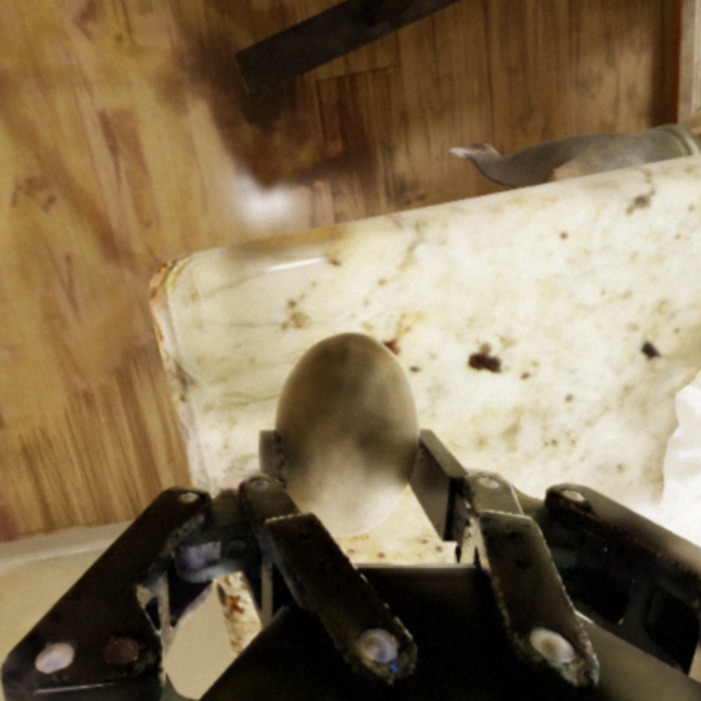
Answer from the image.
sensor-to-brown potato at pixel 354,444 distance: 14 cm.
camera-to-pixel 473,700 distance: 7 cm.
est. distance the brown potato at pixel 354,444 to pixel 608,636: 7 cm.
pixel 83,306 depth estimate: 100 cm.
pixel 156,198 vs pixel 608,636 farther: Pixel 156,198.
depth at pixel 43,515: 108 cm.
